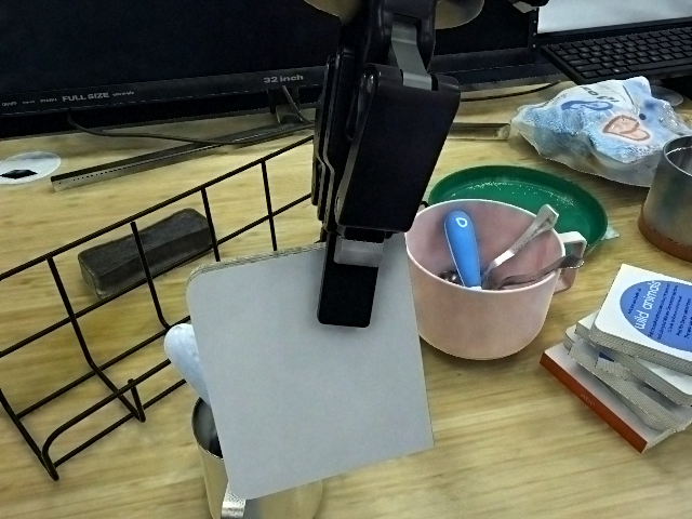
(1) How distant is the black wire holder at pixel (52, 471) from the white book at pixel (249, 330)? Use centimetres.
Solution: About 24.3 centimetres.
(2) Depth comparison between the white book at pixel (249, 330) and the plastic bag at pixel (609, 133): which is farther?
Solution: The plastic bag.
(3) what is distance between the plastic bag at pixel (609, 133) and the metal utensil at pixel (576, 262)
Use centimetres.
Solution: About 30.4 centimetres.
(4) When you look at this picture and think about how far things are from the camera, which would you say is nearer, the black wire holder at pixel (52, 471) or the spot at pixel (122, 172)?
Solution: The black wire holder at pixel (52, 471).
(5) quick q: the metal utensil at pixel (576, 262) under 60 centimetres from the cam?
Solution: Yep.
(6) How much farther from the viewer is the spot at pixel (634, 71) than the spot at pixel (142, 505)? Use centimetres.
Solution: About 43.9 centimetres.
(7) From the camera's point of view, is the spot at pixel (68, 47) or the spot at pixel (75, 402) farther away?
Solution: The spot at pixel (68, 47).
